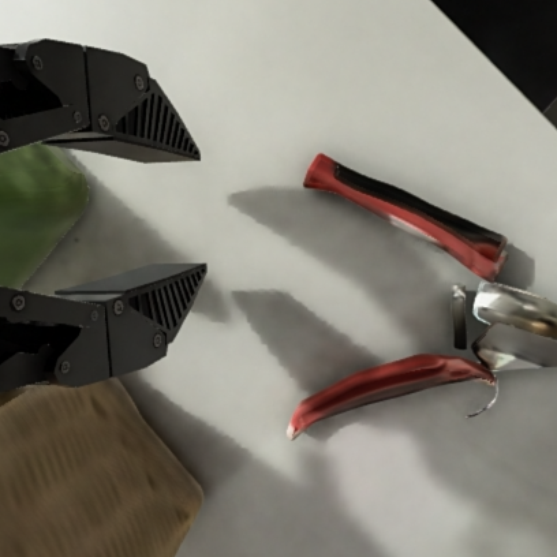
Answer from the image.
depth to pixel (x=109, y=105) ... 13.8 centimeters
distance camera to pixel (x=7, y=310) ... 10.4 centimeters
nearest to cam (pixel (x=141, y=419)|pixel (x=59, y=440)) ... pixel (x=59, y=440)
